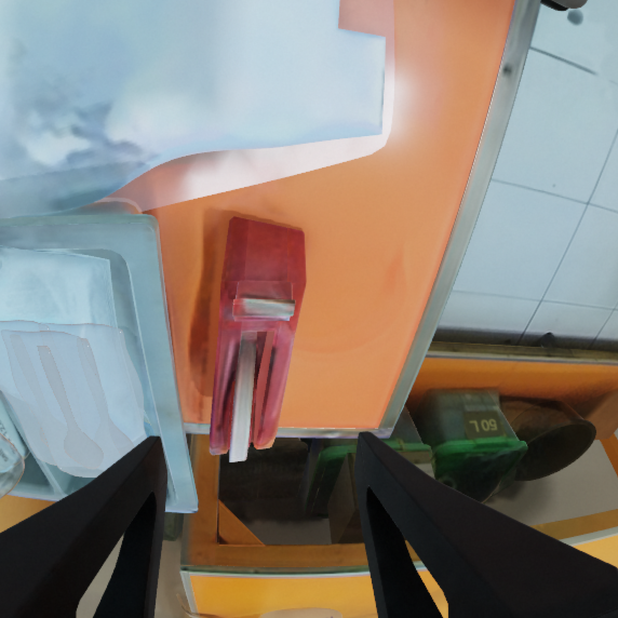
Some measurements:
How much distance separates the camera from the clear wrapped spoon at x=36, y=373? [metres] That's 0.189 metres.
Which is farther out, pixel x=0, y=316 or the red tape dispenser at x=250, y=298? The farther one is the red tape dispenser at x=250, y=298.
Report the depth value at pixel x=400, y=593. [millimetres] The depth is 86 millimetres.
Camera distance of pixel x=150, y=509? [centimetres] The camera is 9.7 centimetres from pixel x=150, y=509.
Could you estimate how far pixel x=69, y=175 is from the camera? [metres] Looks like 0.226 metres.
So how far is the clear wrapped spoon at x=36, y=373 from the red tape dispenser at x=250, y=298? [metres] 0.119 metres or so.
